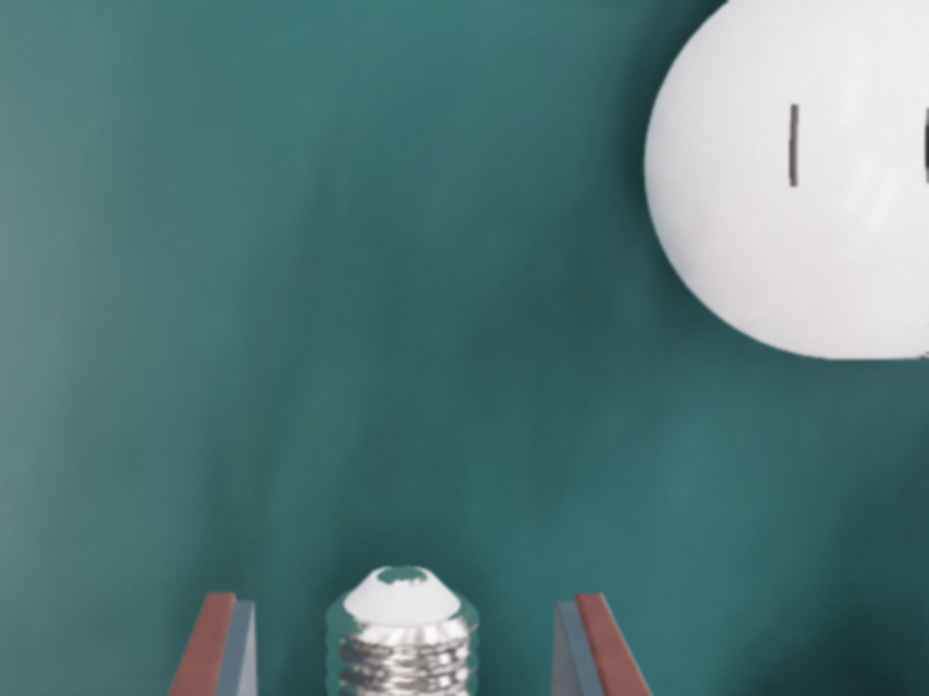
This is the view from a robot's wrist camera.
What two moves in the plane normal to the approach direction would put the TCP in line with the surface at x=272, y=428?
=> left: 2.3 centimeters, then up: 2.4 centimeters
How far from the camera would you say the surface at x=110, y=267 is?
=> 21.3 centimeters
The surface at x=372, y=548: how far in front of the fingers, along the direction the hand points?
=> 3.5 centimeters
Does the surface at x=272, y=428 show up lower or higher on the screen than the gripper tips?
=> higher
